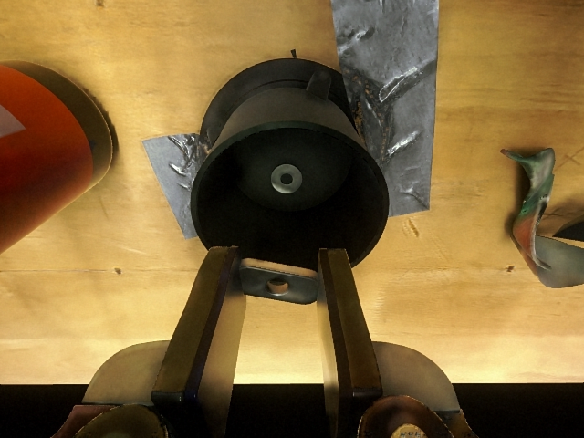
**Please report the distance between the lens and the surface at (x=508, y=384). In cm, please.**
56.9 centimeters.

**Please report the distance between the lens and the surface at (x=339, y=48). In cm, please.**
14.8 centimeters.

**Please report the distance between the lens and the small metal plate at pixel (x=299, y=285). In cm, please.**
7.8 centimeters.

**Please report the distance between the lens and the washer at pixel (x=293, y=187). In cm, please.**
18.0 centimeters.

